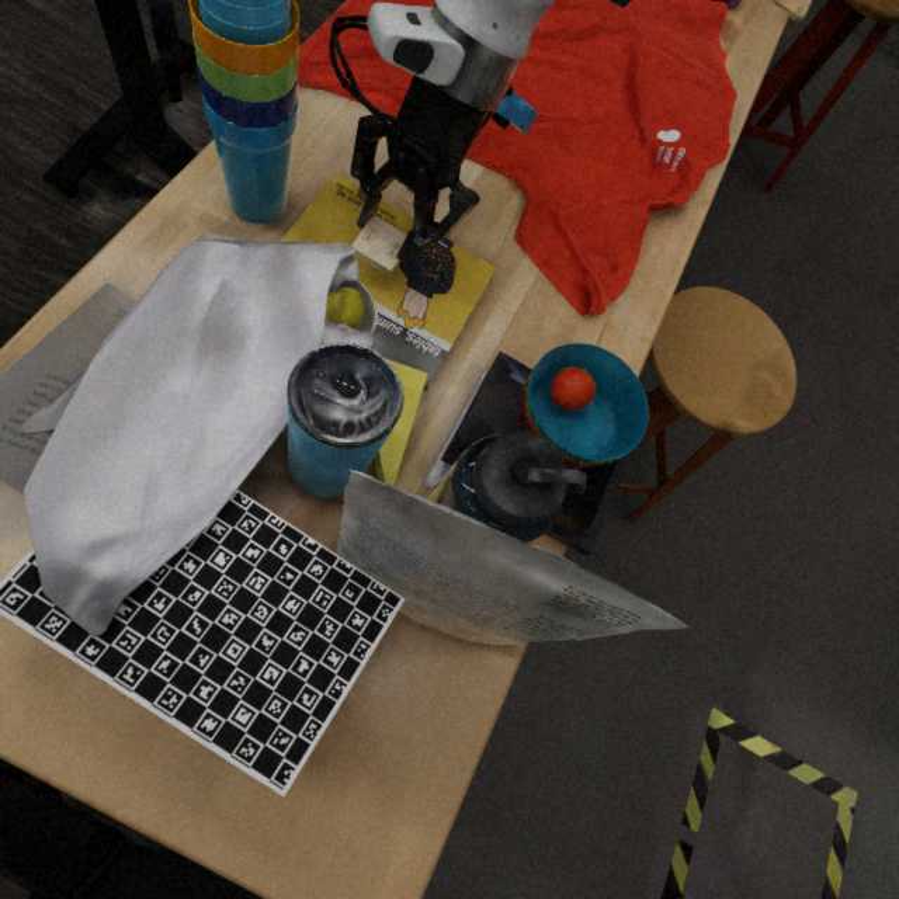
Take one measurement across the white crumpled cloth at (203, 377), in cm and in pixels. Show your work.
True span ≈ 35.8 cm
Edge pixels: (36, 559), (327, 243)
Span in the image = √((327 − 36)² + (559 − 243)²) = 430 px
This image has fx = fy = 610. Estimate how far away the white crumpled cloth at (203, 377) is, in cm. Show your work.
Depth = focal length × true span ÷ span in the image = 610 × 35.8 ÷ 430 = 50.8 cm
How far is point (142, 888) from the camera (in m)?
1.055
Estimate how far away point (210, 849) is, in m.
0.500
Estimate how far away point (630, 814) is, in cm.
157.4
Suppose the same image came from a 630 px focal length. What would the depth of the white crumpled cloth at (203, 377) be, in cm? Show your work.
Depth = focal length × true span ÷ span in the image = 630 × 35.8 ÷ 430 = 52.5 cm
